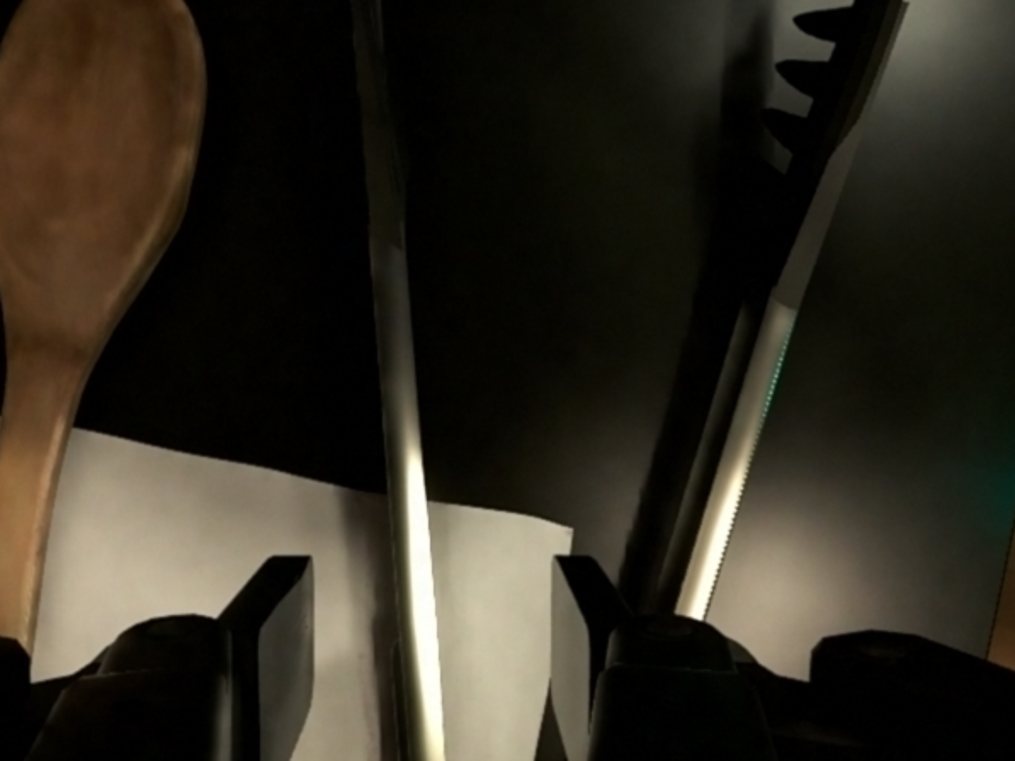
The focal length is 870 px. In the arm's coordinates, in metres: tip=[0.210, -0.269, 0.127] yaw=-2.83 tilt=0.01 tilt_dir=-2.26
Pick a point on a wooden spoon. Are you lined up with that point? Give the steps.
Wooden spoon: at (63, 102)
Going straight down, the gripper lands at: (436, 532)
Gap right in the image ≈ -0.085 m
Gap up in the image ≈ 0.097 m
Image right, in the arm's axes = (cos(yaw), sin(yaw)) = (cos(-2.83), sin(-2.83)) = (-0.952, -0.307)
Image up, in the arm's axes = (-sin(yaw), cos(yaw)) = (0.307, -0.952)
Move = gap right * image right + gap up * image up = -0.085 * (-0.952, -0.307) + 0.097 * (0.307, -0.952) = (0.111, -0.066) m
Goal = tip + move = (0.210, -0.269) + (0.111, -0.066) = (0.321, -0.335) m
Distance to move = sqrt(0.111^2 + (-0.066)^2) = 0.129 m
Lined up (within 0.02 m)? 0.129 >= 0.02, so no
